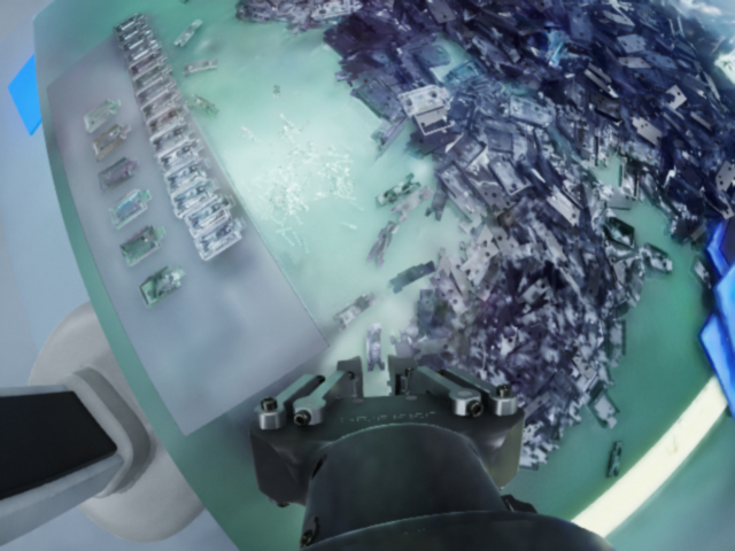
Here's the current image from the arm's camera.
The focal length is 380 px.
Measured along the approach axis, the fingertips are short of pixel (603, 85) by 3 centimetres.
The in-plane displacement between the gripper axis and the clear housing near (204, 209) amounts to 12 centimetres left and 10 centimetres up.
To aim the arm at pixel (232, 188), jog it 10 centimetres left and 11 centimetres up.
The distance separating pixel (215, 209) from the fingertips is 15 centimetres.
